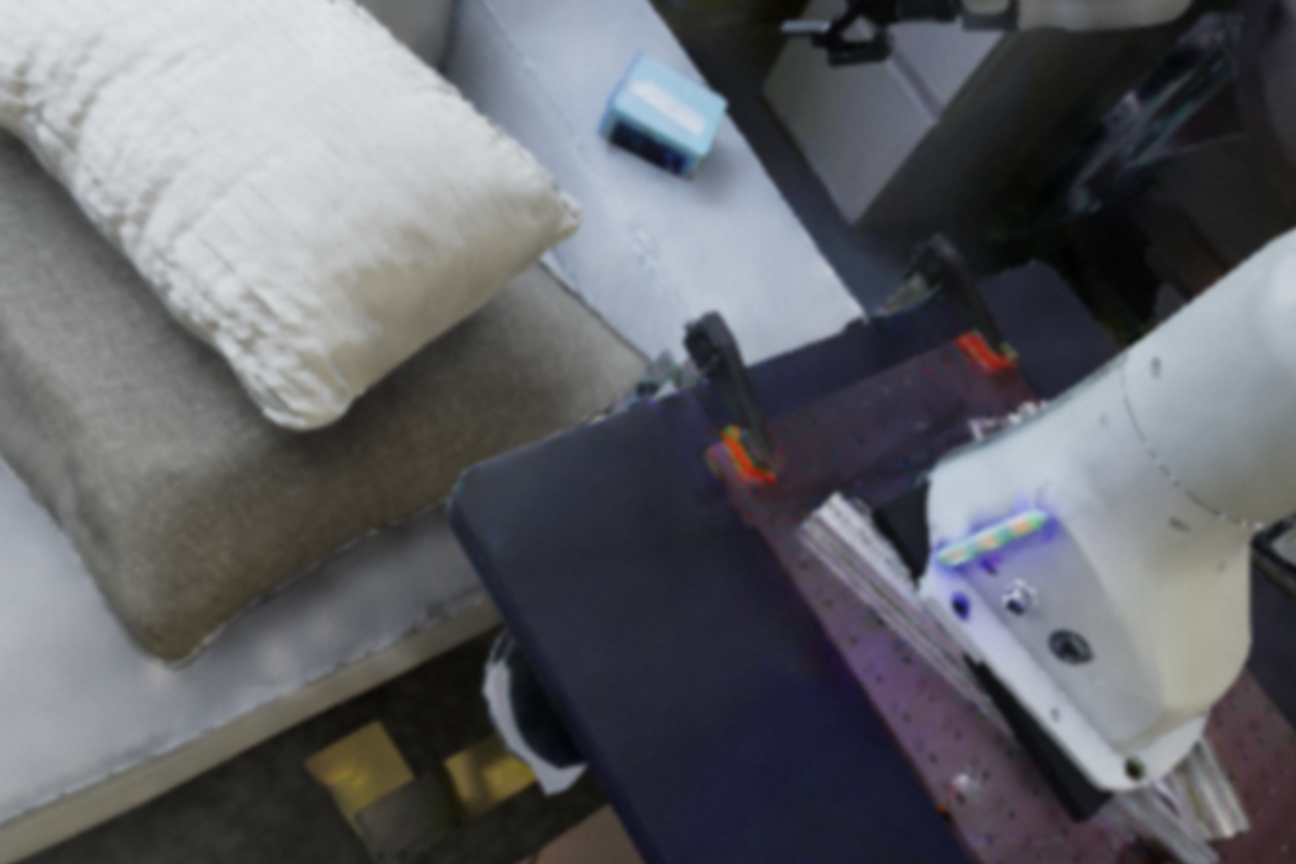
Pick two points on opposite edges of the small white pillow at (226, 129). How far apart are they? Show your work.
Real span: about 23.6 cm
Opposite edges: (112, 245), (352, 2)
Span in pixels = sqrt((352 - 112)^2 + (245 - 2)^2) = 342 px
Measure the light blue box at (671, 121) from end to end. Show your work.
Real span: about 12.0 cm
Opposite edges: (616, 91), (712, 143)
Span in pixels = sqrt((712 - 616)^2 + (143 - 91)^2) = 109 px
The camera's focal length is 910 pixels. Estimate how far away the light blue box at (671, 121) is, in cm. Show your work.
Depth = focal length * real span / span in pixels = 910 * 12.0 / 109 = 100.2 cm
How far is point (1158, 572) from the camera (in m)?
0.452
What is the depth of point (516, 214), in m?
0.635
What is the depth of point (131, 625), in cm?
59.0
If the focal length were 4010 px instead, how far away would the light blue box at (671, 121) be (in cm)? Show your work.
Depth = focal length * real span / span in pixels = 4010 * 12.0 / 109 = 441.5 cm
